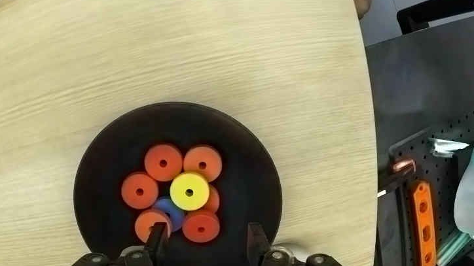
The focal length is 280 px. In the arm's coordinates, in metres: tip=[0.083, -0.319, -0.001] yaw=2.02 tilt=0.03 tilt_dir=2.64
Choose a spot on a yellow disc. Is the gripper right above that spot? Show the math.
Yellow disc: at (180, 183)
Spot straight below the gripper: (204, 190)
Offset right in the picture ≈ -0.022 m
Offset up in the picture ≈ 0.007 m
Picture right, in the arm's axes = (cos(yaw), sin(yaw)) = (cos(2.02), sin(2.02)) = (-0.434, 0.901)
Picture up, in the arm's axes = (-sin(yaw), cos(yaw)) = (-0.901, -0.434)
Move = offset right × picture right + offset up × picture up = -0.022 × (-0.434, 0.901) + 0.007 × (-0.901, -0.434) = (0.003, -0.023) m
Target = tip + move = (0.083, -0.319) + (0.003, -0.023) = (0.086, -0.342) m
Distance to move = √(0.003² + (-0.023)²) = 0.023 m
Lined up (within 0.02 m)? 0.023 ≥ 0.02, so no
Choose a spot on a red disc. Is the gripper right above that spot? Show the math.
Red disc: at (156, 167)
Spot straight below the gripper: (204, 190)
Offset right in the picture ≈ -0.045 m
Offset up in the picture ≈ 0.019 m
Picture right, in the arm's axes = (cos(yaw), sin(yaw)) = (cos(2.02), sin(2.02)) = (-0.434, 0.901)
Picture up, in the arm's axes = (-sin(yaw), cos(yaw)) = (-0.901, -0.434)
Move = offset right × picture right + offset up × picture up = -0.045 × (-0.434, 0.901) + 0.019 × (-0.901, -0.434) = (0.002, -0.049) m
Target = tip + move = (0.083, -0.319) + (0.002, -0.049) = (0.085, -0.368) m
Distance to move = √(0.002² + (-0.049)²) = 0.049 m
Lined up (within 0.02 m)? 0.049 ≥ 0.02, so no
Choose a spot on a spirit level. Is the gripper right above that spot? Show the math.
Spirit level: at (419, 189)
Spot straight below the gripper: (204, 190)
Offset right in the picture ≈ 0.329 m
Offset up in the picture ≈ -0.031 m
Picture right, in the arm's axes = (cos(yaw), sin(yaw)) = (cos(2.02), sin(2.02)) = (-0.434, 0.901)
Picture up, in the arm's axes = (-sin(yaw), cos(yaw)) = (-0.901, -0.434)
Move = offset right × picture right + offset up × picture up = 0.329 × (-0.434, 0.901) + (-0.031) × (-0.901, -0.434) = (-0.115, 0.310) m
Target = tip + move = (0.083, -0.319) + (-0.115, 0.310) = (-0.032, -0.009) m
Distance to move = √((-0.115)² + 0.310²) = 0.331 m
Lined up (within 0.02 m)? 0.331 ≥ 0.02, so no
